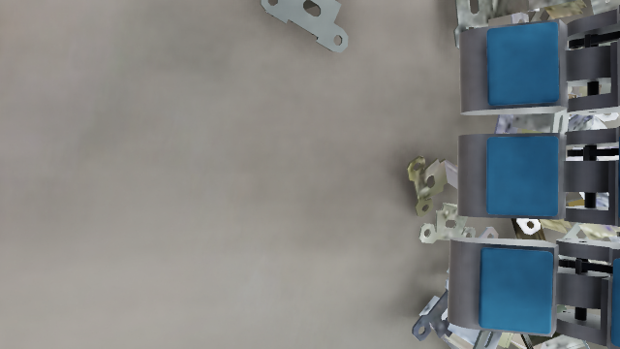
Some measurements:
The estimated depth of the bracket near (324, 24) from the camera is 156 mm.
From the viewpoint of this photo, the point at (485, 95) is 136 mm away.
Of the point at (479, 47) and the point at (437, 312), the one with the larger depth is the point at (437, 312).
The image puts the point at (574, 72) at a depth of 134 mm.
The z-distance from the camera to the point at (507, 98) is 132 mm.
